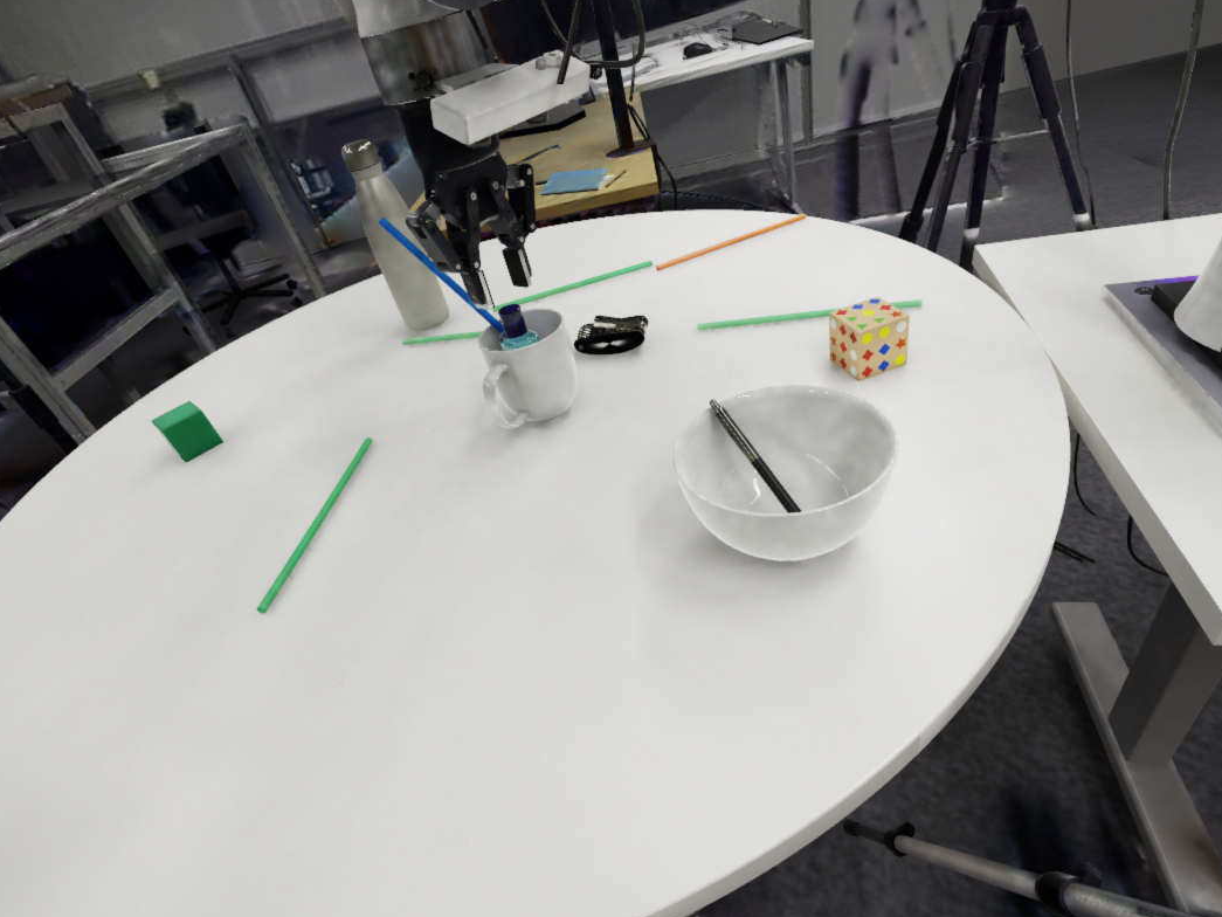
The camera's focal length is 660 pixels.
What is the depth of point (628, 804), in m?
0.379
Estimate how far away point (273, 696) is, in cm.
49.7
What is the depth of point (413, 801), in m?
0.408
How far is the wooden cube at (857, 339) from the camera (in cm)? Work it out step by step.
Real span ≈ 7.4 cm
Edge pixels: (829, 339), (908, 339)
Span in the image = 908 - 829 = 79 px
Depth = focal length · real span / span in the image = 660 · 7.4 / 79 = 61.8 cm
